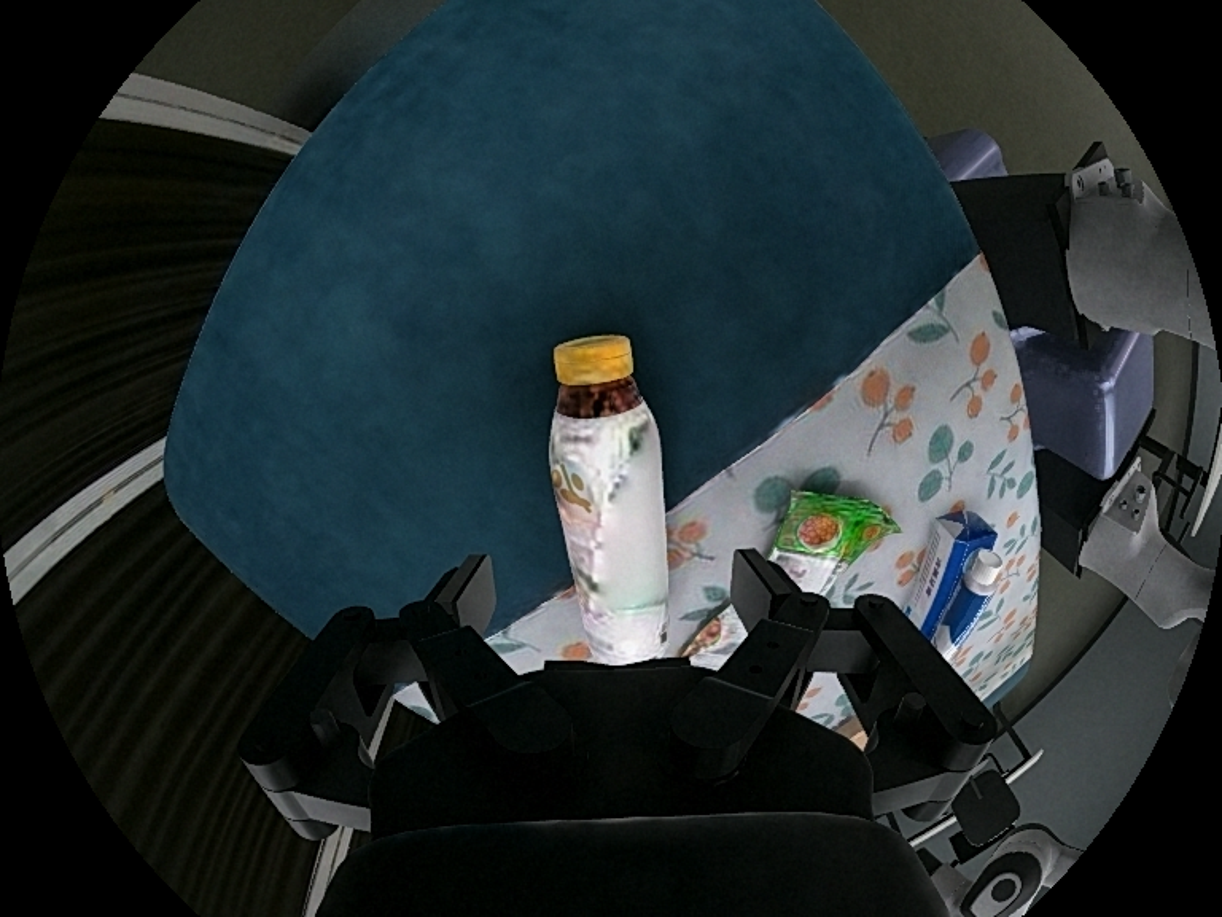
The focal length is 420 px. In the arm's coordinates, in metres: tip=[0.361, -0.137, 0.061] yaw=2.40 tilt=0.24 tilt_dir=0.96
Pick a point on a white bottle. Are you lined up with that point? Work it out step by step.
White bottle: at (618, 551)
Spot straight below the gripper: (605, 488)
Error right in the image ≈ 0.006 m
Error up in the image ≈ -0.039 m
Image right, in the arm's axes = (cos(yaw), sin(yaw)) = (cos(2.40), sin(2.40)) = (-0.737, 0.675)
Image up, in the arm's axes = (-sin(yaw), cos(yaw)) = (-0.675, -0.737)
Move = error right × image right + error up × image up = 0.006 × (-0.737, 0.675) + (-0.039) × (-0.675, -0.737) = (0.022, 0.033) m
New position = tip + move = (0.361, -0.137) + (0.022, 0.033) = (0.383, -0.104) m
Distance to move = √(0.022² + 0.033²) = 0.040 m
Lined up (within 0.02 m)? 0.040 ≥ 0.02, so no
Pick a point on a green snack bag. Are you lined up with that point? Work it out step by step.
Green snack bag: at (847, 522)
Spot straight below the gripper: (605, 488)
Error right in the image ≈ 0.178 m
Error up in the image ≈ -0.061 m
Image right, in the arm's axes = (cos(yaw), sin(yaw)) = (cos(2.40), sin(2.40)) = (-0.737, 0.675)
Image up, in the arm's axes = (-sin(yaw), cos(yaw)) = (-0.675, -0.737)
Move = error right × image right + error up × image up = 0.178 × (-0.737, 0.675) + (-0.061) × (-0.675, -0.737) = (-0.090, 0.165) m
New position = tip + move = (0.361, -0.137) + (-0.090, 0.165) = (0.271, 0.028) m
Distance to move = √((-0.090)² + 0.165²) = 0.188 m
Lined up (within 0.02 m)? 0.188 ≥ 0.02, so no
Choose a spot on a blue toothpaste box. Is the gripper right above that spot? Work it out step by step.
Blue toothpaste box: at (952, 548)
Spot straight below the gripper: (605, 488)
Error right in the image ≈ 0.297 m
Error up in the image ≈ -0.092 m
Image right, in the arm's axes = (cos(yaw), sin(yaw)) = (cos(2.40), sin(2.40)) = (-0.737, 0.675)
Image up, in the arm's axes = (-sin(yaw), cos(yaw)) = (-0.675, -0.737)
Move = error right × image right + error up × image up = 0.297 × (-0.737, 0.675) + (-0.092) × (-0.675, -0.737) = (-0.157, 0.268) m
New position = tip + move = (0.361, -0.137) + (-0.157, 0.268) = (0.204, 0.131) m
Distance to move = √((-0.157)² + 0.268²) = 0.311 m
Lined up (within 0.02 m)? 0.311 ≥ 0.02, so no
